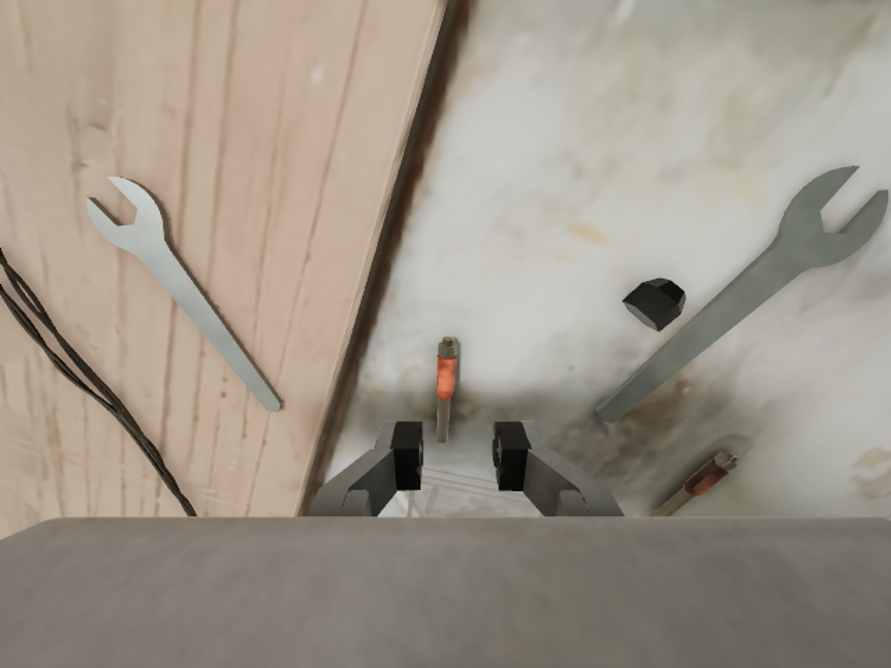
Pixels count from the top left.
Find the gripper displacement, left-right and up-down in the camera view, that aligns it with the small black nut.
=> 8.3cm to the right; 4.5cm up
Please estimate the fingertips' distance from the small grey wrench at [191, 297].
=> 11.6cm
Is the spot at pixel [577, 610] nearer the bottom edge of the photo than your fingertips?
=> yes
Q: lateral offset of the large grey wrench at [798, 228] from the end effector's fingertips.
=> 14.3cm to the right
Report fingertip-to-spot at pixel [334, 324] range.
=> 6.6cm
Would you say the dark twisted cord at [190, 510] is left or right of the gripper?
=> left
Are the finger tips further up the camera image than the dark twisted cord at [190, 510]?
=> yes
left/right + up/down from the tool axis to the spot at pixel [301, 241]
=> 5.9cm to the left; 7.0cm up
